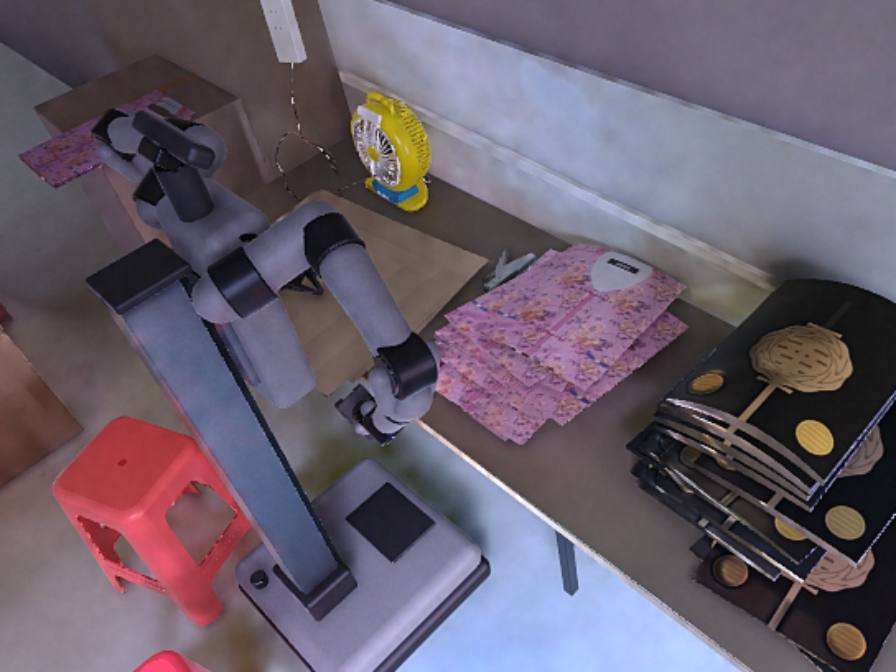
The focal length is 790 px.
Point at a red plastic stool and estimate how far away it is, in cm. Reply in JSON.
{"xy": [124, 485], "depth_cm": 190.7}
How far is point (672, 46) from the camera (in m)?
1.390
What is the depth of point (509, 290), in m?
1.739
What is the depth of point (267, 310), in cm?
133.1
